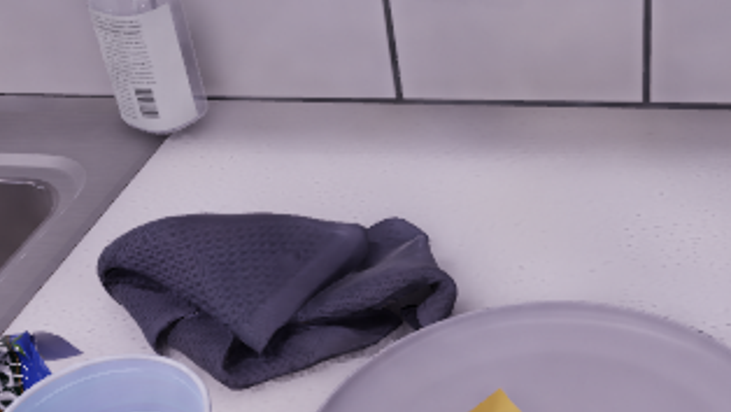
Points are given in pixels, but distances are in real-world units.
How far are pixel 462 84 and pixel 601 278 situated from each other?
259 millimetres

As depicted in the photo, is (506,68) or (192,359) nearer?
(192,359)

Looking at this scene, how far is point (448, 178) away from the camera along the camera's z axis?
0.789 metres

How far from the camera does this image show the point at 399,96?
892 millimetres

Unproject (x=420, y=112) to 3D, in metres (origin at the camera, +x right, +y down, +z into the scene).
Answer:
(0.045, -0.076, 0.878)

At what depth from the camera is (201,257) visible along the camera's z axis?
637mm

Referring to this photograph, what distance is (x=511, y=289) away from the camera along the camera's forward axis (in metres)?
0.668

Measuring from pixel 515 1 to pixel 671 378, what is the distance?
35.0 cm

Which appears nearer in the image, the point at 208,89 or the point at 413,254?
the point at 413,254

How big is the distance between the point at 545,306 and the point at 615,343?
47 mm

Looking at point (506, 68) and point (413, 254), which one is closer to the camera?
point (413, 254)

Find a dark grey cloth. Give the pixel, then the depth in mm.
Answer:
[278,285], 637 mm

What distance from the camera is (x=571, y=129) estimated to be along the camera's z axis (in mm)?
823

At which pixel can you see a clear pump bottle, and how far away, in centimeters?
(143, 15), 83.9 centimeters

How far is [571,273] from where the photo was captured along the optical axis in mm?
673

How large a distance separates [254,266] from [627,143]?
31.7 cm

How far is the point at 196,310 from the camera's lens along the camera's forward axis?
651 mm

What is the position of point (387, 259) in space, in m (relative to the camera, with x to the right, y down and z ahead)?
(0.014, 0.034, 0.678)

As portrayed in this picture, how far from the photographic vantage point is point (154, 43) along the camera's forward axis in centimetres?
85.4
